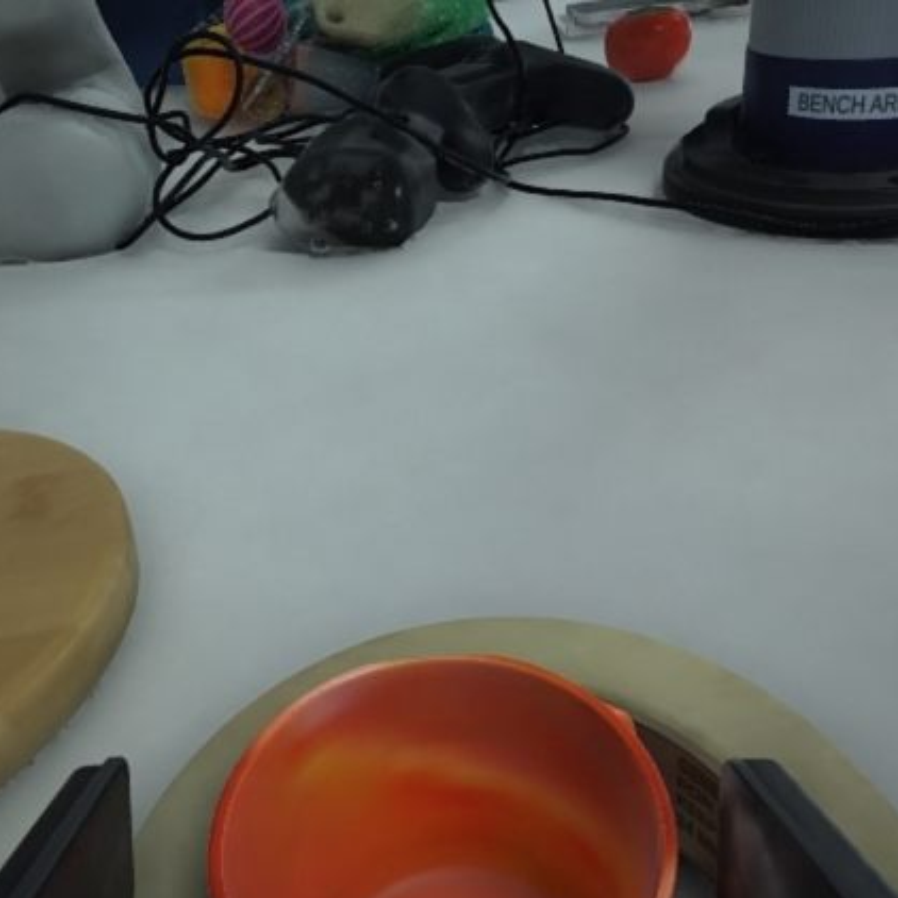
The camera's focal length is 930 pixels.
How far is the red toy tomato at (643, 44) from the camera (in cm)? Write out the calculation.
Physical span ≈ 5.7 cm
Edge pixels: (604, 44), (689, 44)
Span in pixels = 689 - 604 = 85 px
Distance = focal length * physical span / span in pixels = 930 * 5.7 / 85 = 62.4 cm
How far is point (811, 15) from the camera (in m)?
0.375
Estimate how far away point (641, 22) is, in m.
0.634
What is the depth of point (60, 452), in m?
0.266
